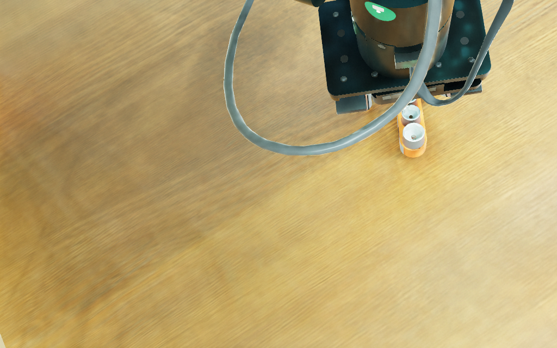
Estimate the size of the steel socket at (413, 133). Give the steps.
True size ≈ 1.9 cm
Endpoints: (413, 122), (413, 148)
Apparent size = 148 − 122 = 26 px
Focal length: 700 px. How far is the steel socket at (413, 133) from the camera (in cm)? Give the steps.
Distance from the camera = focal length × true size / apparent size = 700 × 1.9 / 26 = 51.2 cm
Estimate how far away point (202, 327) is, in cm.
48.6
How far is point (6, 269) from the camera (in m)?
0.532
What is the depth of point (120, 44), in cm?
61.6
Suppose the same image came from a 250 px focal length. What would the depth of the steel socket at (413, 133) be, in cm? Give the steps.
Distance from the camera = focal length × true size / apparent size = 250 × 1.9 / 26 = 18.3 cm
